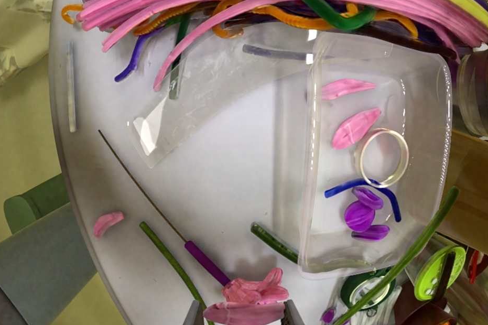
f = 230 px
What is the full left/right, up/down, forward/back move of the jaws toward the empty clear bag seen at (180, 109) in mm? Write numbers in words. left: forty-six millimetres, up: one hundred forty-one millimetres, forward: thirty-seven millimetres
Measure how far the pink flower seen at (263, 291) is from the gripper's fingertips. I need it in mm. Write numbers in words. fifty-seven millimetres
